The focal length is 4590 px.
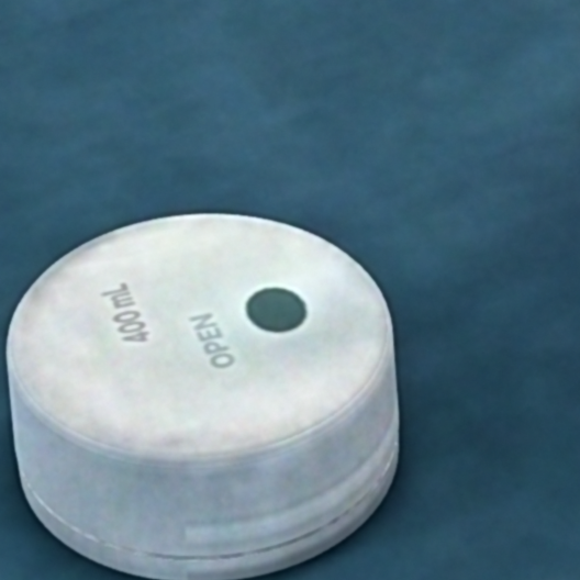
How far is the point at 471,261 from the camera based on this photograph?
512mm

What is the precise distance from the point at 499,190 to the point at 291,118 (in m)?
0.028

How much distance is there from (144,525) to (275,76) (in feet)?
0.286

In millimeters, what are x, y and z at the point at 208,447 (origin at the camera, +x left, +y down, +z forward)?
(8, 16, 464)

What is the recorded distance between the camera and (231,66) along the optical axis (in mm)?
542

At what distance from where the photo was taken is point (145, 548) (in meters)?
0.472

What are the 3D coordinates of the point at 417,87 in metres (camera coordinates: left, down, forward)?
(-0.015, -0.024, 0.538)

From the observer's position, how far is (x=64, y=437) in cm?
46.8

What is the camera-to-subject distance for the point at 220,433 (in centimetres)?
46.6

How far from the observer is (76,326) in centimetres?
48.0

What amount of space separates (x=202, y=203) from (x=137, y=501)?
0.063 metres

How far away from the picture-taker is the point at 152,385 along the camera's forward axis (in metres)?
0.472

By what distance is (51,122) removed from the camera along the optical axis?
0.535m

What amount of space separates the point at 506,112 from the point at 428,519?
71mm

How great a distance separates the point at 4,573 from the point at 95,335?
26mm

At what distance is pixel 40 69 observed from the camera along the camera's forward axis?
21.39 inches

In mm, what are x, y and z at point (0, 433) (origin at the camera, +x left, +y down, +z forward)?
(31, 15, 493)
